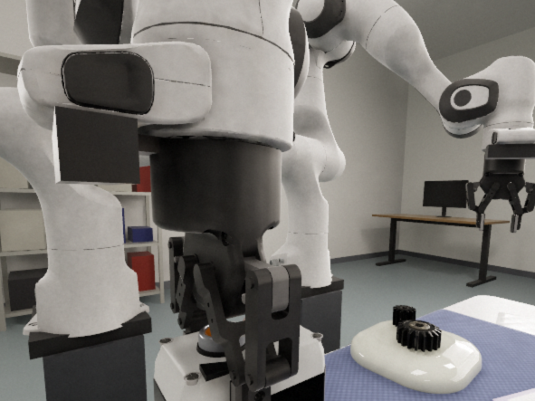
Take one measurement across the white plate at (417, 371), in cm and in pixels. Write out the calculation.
Actual size ≈ 15.1 cm
Edges: (350, 345), (480, 369)
Size in the image = sqrt((480 - 350)^2 + (369 - 345)^2) = 132 px
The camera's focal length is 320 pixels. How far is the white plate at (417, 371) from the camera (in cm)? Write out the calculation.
Depth = focal length * actual size / size in the image = 320 * 15.1 / 132 = 36.6 cm
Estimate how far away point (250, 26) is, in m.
0.149
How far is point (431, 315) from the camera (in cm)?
56.2
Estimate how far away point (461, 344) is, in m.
0.397
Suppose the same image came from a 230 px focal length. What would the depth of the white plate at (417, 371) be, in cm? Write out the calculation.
Depth = focal length * actual size / size in the image = 230 * 15.1 / 132 = 26.3 cm
